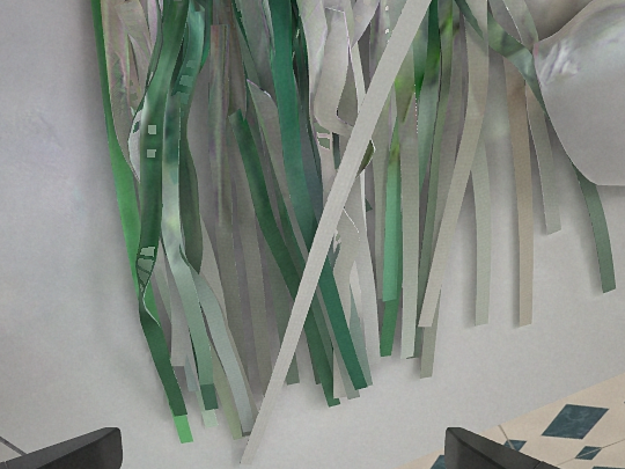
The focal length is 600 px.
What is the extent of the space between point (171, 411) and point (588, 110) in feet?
1.073

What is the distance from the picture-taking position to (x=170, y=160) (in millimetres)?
282

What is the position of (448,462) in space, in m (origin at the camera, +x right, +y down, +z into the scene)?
(0.036, 0.060, 0.156)

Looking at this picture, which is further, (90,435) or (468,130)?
(468,130)

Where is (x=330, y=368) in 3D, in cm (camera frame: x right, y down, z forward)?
(1.2, 9.3, 41.4)

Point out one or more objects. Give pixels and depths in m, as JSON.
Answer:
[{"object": "white strip", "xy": [318, 250], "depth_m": 0.310}]

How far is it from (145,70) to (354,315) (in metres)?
0.187

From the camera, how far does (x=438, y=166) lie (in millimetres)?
329

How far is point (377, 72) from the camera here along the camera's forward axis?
0.247 metres

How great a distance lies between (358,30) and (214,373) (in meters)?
0.250

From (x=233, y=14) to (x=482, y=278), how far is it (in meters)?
0.230

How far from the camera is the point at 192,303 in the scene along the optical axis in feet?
1.119

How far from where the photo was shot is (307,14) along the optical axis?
239 millimetres

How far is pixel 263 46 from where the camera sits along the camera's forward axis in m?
0.256

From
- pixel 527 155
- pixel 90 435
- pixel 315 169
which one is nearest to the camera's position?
pixel 90 435

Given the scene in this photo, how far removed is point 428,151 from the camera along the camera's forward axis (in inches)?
12.59

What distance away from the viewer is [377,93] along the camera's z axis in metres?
0.253

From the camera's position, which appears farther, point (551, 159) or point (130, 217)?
point (551, 159)
